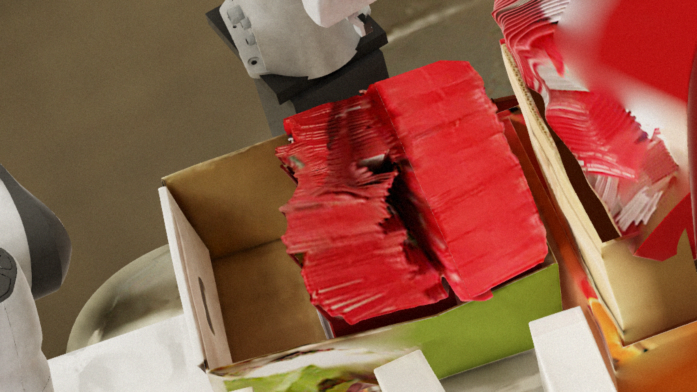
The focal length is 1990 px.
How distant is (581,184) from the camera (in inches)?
89.42

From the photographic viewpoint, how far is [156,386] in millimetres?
2337

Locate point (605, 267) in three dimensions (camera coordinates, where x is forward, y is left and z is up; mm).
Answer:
(1995, -258, -71)

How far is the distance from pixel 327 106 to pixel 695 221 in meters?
0.498

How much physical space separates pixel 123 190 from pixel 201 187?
1509 millimetres

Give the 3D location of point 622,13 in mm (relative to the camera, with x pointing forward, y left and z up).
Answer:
(2103, -290, 193)

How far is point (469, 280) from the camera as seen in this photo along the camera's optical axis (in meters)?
2.122

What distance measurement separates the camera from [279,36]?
256.8 centimetres

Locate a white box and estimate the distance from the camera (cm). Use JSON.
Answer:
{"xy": [579, 359], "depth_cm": 209.3}

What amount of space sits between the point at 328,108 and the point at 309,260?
22.9 cm

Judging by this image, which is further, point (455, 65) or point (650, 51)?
point (455, 65)

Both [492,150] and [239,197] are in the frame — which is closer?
[492,150]

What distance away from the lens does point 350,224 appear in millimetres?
2208

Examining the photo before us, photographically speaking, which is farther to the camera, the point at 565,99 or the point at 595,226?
the point at 595,226

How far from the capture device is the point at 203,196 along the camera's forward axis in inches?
93.79

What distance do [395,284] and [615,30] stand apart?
35.8 cm

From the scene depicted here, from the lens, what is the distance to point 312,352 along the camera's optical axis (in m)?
2.146

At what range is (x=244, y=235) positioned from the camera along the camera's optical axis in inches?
95.66
